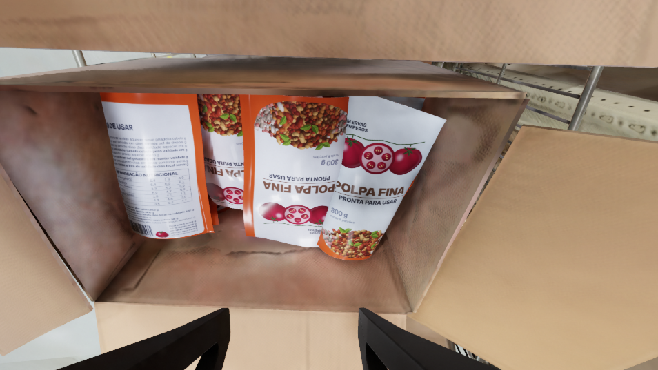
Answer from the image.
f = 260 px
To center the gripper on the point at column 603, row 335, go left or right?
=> With the gripper as reference, the point at column 603, row 335 sits to the right.
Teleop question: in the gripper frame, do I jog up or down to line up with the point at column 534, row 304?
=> In the tool frame, pointing straight at the point at column 534, row 304 requires the gripper to move down.
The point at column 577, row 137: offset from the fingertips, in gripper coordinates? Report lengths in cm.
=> The hand-frame displacement from the fingertips to the point at column 577, row 137 is 13.6 cm to the right, 7.9 cm up and 2.7 cm forward.
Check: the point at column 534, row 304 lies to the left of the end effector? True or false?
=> False.
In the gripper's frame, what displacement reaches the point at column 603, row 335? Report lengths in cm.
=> In the end effector's own frame, reaching the point at column 603, row 335 takes a move of 17.2 cm to the right, 2.9 cm down and 2.9 cm forward.
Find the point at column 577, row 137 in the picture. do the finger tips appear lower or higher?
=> The finger tips are lower in the picture.
